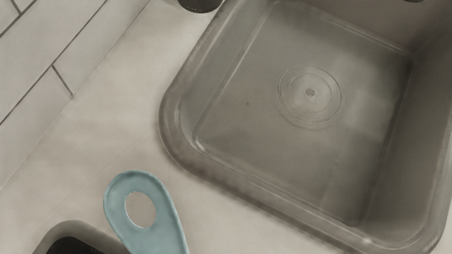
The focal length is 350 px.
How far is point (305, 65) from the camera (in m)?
0.320
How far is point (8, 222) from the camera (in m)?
0.184
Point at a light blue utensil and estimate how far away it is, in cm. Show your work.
Location: (143, 239)
Edges: (111, 227), (174, 206)
Size in pixels = sqrt((174 - 111)^2 + (227 - 206)^2) = 66 px
Real size ≈ 2.9 cm
Distance from the camera = focal length * real size / size in pixels = 350 * 2.9 / 66 = 15.4 cm
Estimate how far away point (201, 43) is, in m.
0.235
